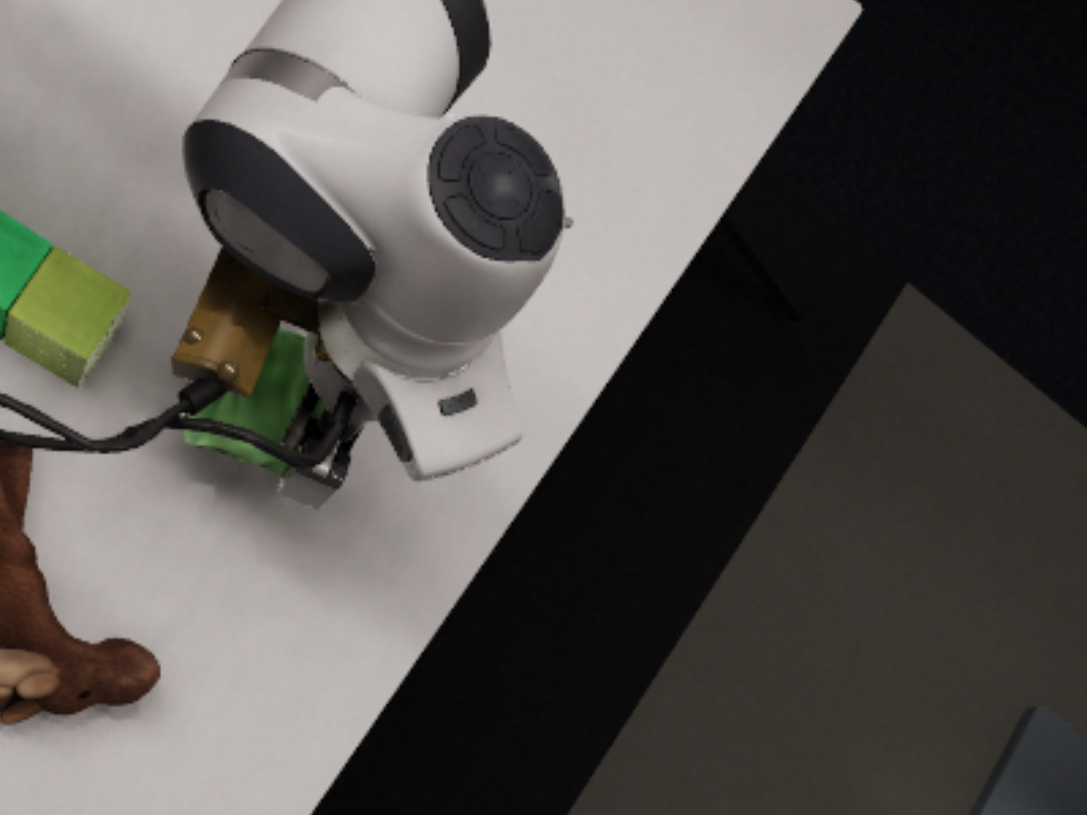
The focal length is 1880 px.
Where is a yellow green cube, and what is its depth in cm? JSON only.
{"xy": [61, 294], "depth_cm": 114.6}
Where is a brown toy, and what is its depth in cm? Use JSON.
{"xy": [9, 590], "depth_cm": 108.9}
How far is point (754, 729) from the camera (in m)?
2.101
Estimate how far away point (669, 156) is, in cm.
138.1
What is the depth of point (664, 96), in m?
1.394
